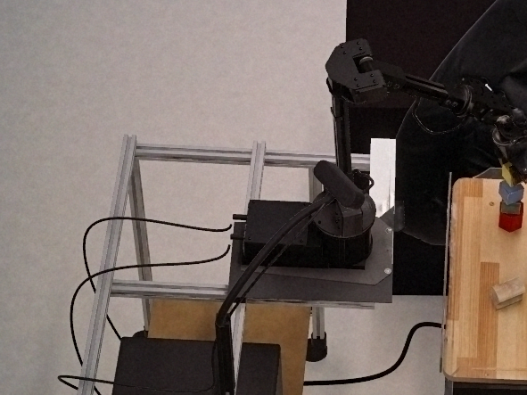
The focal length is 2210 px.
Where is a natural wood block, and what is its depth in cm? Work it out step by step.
Position in the image: (509, 289)
Opposite edges: (491, 300), (525, 286)
Apparent span = √((525 - 491)² + (300 - 286)²) = 37 px
Actual span ≈ 5.7 cm
Depth = focal length × actual span / apparent span = 2210 × 5.7 / 37 = 340.5 cm
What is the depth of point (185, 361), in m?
3.421
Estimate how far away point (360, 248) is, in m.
3.372
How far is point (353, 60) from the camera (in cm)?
314.4
